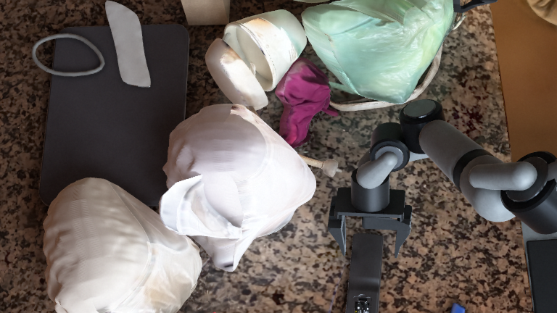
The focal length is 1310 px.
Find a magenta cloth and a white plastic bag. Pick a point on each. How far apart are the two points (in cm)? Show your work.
Magenta cloth: pixel (304, 92), depth ≈ 210.0 cm
White plastic bag: pixel (215, 173), depth ≈ 191.2 cm
Offset in the image plane ≈ 18.5 cm
Depth offset = 210.0 − 191.2 = 18.8 cm
Distance = √(offset in the image plane² + depth offset²) = √(18.5² + 18.8²) = 26.4 cm
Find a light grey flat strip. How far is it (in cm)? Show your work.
Location: (124, 43)
Opposite edges: (115, 46), (142, 40)
Size in the image = √((142 − 115)² + (46 − 40)²) = 28 px
True size ≈ 4.7 cm
Depth = focal length × true size ÷ size in the image = 1310 × 4.7 ÷ 28 = 219.9 cm
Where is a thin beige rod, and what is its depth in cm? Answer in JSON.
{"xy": [327, 167], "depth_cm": 205.3}
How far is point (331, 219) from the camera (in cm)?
196.4
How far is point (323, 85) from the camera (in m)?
2.102
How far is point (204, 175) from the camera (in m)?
1.925
